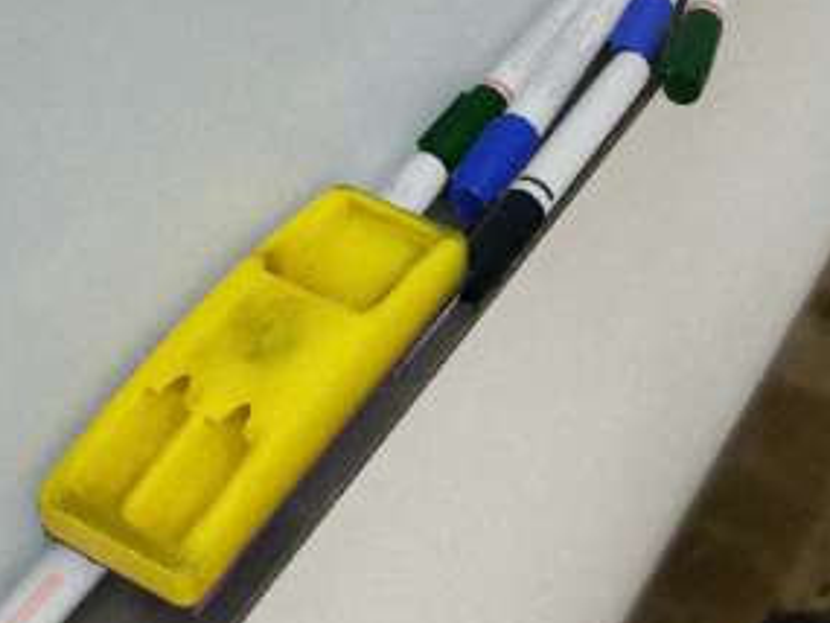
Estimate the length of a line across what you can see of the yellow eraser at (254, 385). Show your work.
Physical size ~ 5.7 cm
Edge pixels: (178, 323), (331, 448)
Size in pixels = sqrt((331 - 178)**2 + (448 - 323)**2) = 198 px
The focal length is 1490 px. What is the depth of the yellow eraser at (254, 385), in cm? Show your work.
Distance from the camera = focal length * physical size / size in pixels = 1490 * 5.7 / 198 = 42.9 cm
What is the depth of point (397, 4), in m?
0.489
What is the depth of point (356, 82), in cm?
48.3
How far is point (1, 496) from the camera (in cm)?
38.8
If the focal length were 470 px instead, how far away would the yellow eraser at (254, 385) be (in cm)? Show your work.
Distance from the camera = focal length * physical size / size in pixels = 470 * 5.7 / 198 = 13.5 cm
